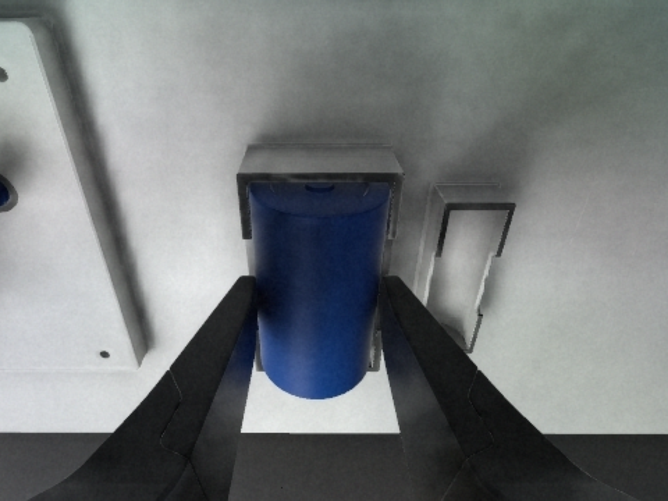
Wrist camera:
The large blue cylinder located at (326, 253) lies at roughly 8.8 cm from the camera.
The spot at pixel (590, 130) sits 11.3 cm from the camera.
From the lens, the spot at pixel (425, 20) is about 9.7 cm away.
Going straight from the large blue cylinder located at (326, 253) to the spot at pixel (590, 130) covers 8.0 cm.
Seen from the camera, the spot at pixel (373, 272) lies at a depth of 9.8 cm.
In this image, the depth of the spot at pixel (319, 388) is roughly 11.1 cm.
